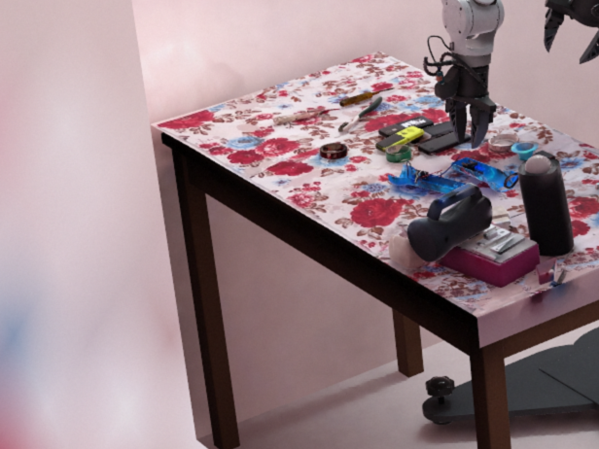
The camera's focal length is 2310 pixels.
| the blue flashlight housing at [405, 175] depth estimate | 4.50 m |
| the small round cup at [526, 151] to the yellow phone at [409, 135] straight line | 0.27 m |
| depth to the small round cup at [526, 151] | 4.51 m |
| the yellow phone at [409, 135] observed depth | 4.65 m |
